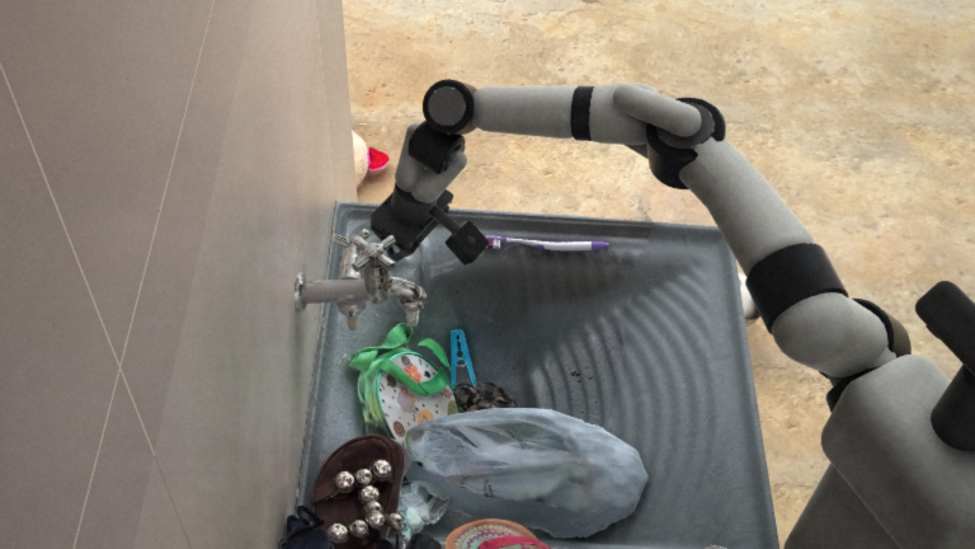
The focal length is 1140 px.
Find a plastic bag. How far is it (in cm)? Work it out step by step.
Position in the image: (554, 453)
Edge pixels: (405, 439), (640, 493)
Size in pixels = √((640 − 405)² + (493 − 439)²) = 241 px
Physical size ≈ 30.8 cm
Depth = focal length × physical size / size in pixels = 1140 × 30.8 / 241 = 145.7 cm
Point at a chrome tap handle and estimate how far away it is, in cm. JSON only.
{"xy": [373, 253], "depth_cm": 124.6}
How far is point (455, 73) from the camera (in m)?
3.418
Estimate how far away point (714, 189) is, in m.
1.226
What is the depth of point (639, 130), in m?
1.295
